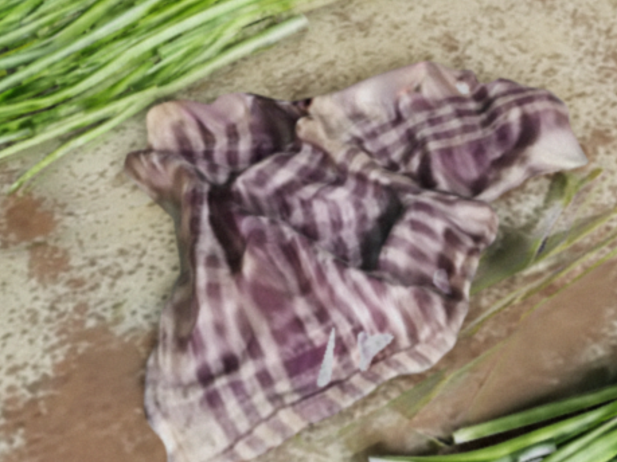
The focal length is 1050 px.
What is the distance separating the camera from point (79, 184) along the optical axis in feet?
1.744

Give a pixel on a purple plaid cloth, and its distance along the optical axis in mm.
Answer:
(338, 258), 467 mm

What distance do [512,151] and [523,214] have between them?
1.22 inches

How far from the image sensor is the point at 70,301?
490 millimetres

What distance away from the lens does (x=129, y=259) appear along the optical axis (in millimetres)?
501

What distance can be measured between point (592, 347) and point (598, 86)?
0.524ft

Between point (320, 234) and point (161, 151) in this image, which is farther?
point (161, 151)

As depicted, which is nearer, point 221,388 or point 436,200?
point 221,388

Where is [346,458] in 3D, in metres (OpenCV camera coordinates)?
(0.015, 0.093, 0.429)

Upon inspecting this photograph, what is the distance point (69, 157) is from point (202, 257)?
0.117 meters

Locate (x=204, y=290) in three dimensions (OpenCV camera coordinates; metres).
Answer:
(-0.043, 0.026, 0.456)

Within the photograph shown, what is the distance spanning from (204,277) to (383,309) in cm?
7.8

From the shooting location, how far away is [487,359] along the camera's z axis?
449 millimetres

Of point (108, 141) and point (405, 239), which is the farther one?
point (108, 141)

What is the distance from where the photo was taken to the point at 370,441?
1.419 ft

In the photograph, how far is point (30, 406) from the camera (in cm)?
46.0

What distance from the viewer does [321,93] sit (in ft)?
1.817

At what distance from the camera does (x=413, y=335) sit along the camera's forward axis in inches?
17.93
